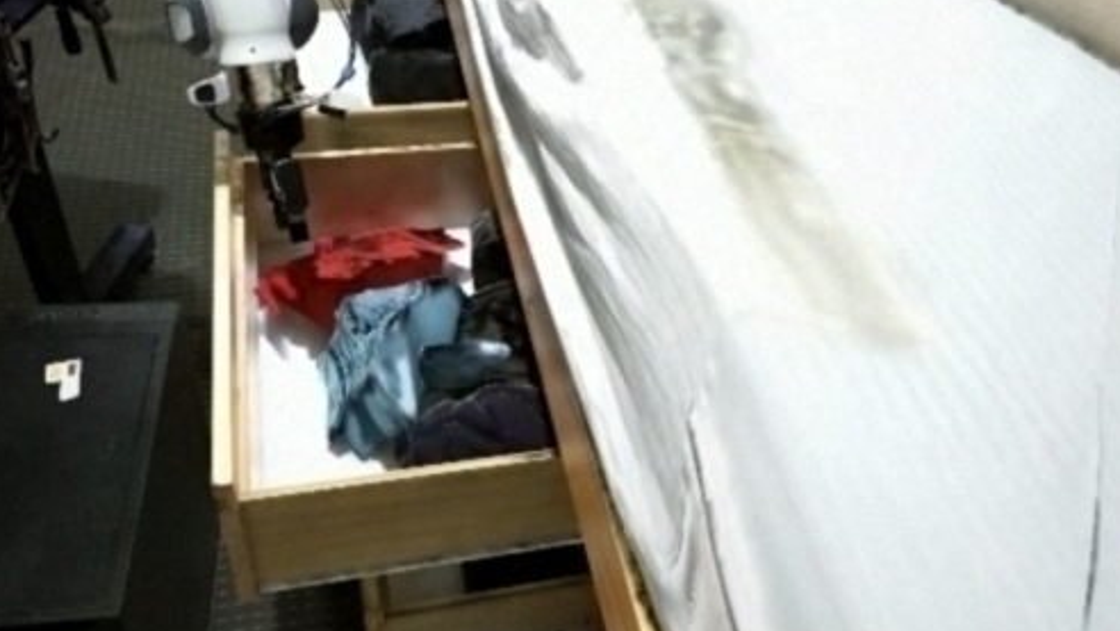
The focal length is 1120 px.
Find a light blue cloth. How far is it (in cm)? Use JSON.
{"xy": [417, 326], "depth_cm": 135.1}
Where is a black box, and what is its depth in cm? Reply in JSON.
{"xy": [121, 520], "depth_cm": 135.8}
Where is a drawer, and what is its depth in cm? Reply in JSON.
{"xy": [472, 627], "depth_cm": 137.5}
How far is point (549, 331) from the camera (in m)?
1.024
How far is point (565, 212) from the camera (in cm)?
92.6
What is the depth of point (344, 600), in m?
1.830
